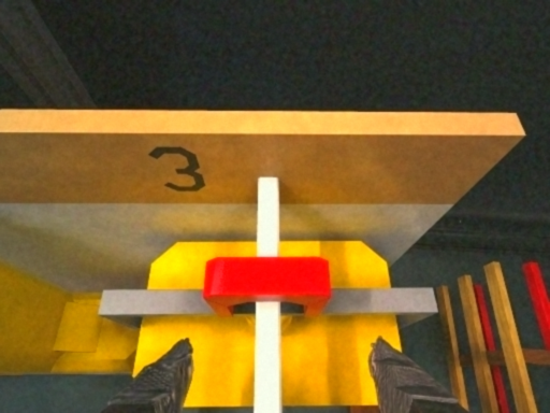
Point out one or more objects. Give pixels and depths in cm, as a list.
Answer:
- toy [298,288]: 10.2 cm

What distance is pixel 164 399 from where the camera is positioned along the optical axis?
3.62 inches

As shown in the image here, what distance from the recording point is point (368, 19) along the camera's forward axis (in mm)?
157

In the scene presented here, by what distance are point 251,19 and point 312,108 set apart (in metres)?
0.065

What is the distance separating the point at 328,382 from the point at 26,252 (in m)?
0.189

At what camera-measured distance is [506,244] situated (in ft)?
1.041

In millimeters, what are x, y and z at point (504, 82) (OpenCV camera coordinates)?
(124, -67, 183)

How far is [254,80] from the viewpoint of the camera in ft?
0.629

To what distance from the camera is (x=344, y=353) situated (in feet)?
0.507

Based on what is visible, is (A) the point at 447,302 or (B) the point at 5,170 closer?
(B) the point at 5,170

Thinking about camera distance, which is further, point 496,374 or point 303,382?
point 496,374

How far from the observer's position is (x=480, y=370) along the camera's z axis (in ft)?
0.806

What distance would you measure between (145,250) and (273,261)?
0.124 m

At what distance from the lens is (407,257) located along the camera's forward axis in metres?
0.329

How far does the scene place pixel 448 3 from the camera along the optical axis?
0.486 ft

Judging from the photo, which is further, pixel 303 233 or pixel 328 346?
pixel 303 233

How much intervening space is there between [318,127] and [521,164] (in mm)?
212

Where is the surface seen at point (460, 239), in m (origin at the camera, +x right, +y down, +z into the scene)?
(0.175, 0.031, 0.319)
